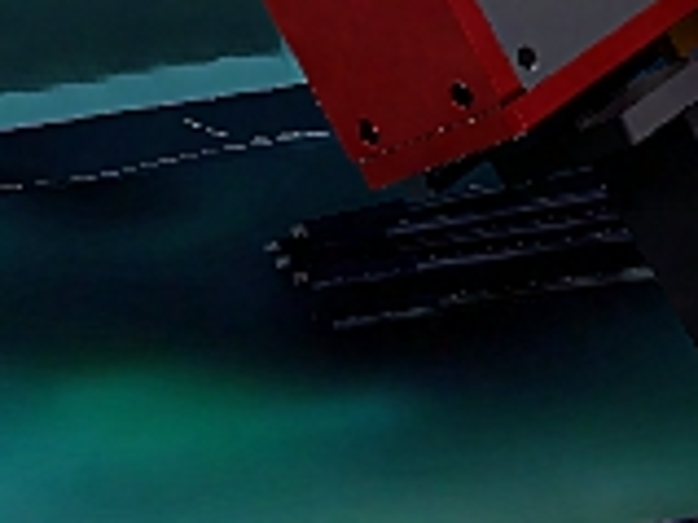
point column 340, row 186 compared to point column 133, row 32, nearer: point column 340, row 186
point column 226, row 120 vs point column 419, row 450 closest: point column 419, row 450
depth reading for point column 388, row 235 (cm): 77
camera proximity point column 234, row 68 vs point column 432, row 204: point column 432, row 204
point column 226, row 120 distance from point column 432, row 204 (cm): 8
